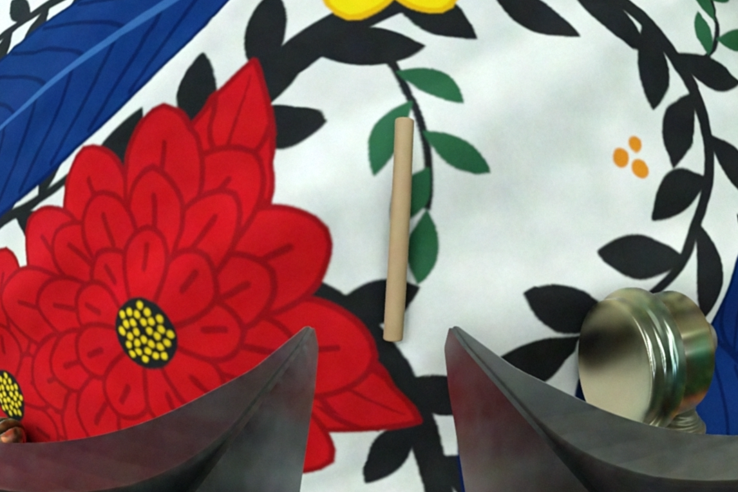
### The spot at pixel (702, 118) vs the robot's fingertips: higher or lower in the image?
higher

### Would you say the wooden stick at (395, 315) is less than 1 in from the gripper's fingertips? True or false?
false

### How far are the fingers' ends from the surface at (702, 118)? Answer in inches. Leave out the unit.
7.6

